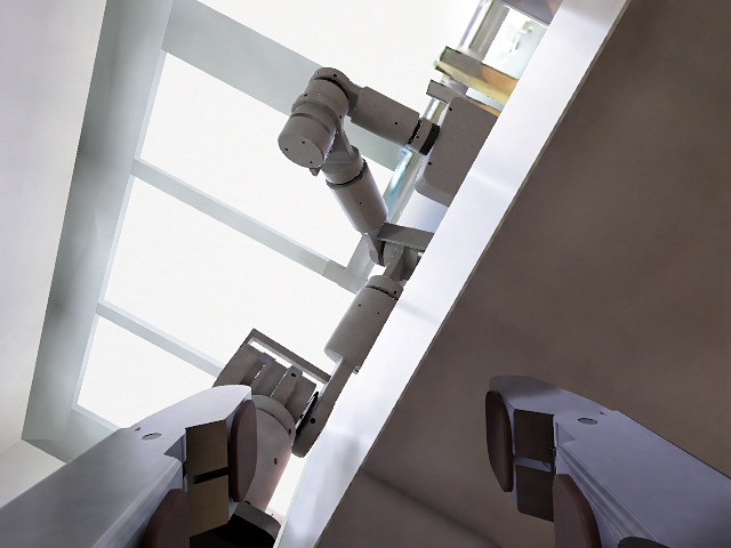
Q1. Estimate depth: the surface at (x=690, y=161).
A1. Close to 8.8 inches.

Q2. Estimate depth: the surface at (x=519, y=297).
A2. Close to 9.5 inches.

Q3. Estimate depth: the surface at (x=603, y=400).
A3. Close to 9.6 inches.

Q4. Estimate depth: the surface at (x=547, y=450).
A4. Close to 4.8 inches.

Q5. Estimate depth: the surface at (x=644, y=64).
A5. Close to 8.6 inches.

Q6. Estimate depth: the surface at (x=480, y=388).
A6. Close to 9.8 inches.

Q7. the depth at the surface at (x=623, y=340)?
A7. Depth: 9.4 inches.

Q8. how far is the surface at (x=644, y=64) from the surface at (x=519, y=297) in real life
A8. About 5.7 inches, straight-line.

